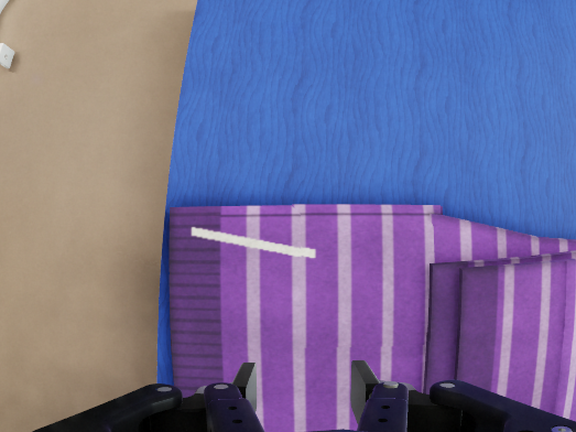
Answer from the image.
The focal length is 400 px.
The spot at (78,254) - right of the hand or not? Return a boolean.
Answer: false
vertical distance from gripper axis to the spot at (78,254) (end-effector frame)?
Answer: The TCP, moving up or down in the tool frame to center on the spot at (78,254), needs to go 5.6 cm up.
